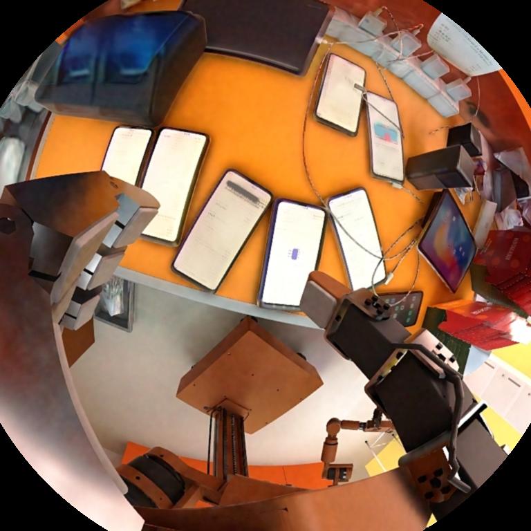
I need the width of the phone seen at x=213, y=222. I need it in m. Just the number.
0.080
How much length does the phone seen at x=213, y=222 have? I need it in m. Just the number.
0.173
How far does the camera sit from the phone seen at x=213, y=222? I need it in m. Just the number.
0.286
